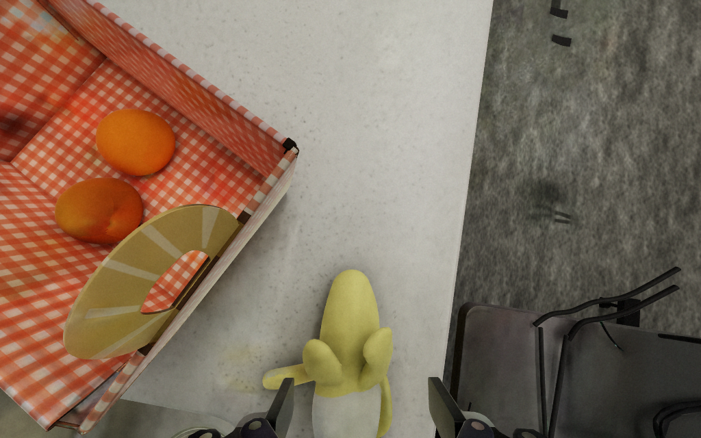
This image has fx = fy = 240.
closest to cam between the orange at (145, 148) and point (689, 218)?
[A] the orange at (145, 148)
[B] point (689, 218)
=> A
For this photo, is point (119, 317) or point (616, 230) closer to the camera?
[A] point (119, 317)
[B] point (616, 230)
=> A
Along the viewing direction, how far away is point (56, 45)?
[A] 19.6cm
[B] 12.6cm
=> A
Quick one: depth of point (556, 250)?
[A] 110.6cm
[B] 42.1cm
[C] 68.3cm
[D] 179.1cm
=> A
